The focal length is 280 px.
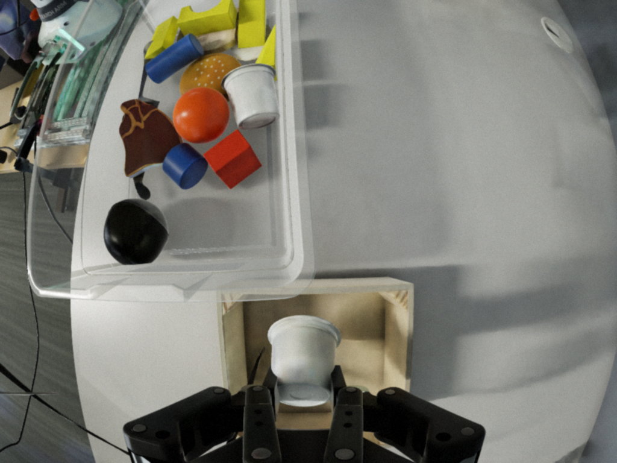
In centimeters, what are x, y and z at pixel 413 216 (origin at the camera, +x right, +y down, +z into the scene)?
(9.6, -1.3, 24.6)

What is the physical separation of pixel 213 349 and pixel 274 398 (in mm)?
128

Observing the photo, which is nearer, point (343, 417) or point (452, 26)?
point (343, 417)

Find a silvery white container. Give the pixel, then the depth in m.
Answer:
[246, 87], 0.206 m

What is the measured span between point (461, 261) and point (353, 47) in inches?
9.85

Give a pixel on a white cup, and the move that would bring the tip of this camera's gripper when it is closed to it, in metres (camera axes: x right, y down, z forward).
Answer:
(303,359), offset (-0.001, -0.022, -0.017)

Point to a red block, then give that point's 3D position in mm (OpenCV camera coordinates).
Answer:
(234, 164), at (-60, -54, 218)

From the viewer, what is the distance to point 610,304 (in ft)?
0.77

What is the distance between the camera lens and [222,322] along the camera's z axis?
6.93 inches

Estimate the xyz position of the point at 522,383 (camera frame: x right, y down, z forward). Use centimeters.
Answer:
(24.7, 17.5, 22.9)

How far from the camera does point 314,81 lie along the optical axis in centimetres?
25.9

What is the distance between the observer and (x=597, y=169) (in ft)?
0.83

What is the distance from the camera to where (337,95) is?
0.845 ft

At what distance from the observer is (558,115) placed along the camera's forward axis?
26.0 centimetres

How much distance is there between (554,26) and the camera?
278 millimetres

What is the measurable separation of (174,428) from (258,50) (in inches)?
12.31

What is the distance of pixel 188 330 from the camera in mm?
236

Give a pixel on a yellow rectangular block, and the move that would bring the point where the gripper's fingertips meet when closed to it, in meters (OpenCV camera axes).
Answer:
[250, 24], offset (-0.059, -0.315, 0.077)

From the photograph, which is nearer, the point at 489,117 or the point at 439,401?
the point at 439,401

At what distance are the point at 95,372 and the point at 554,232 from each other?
552 millimetres

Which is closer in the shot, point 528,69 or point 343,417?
point 343,417
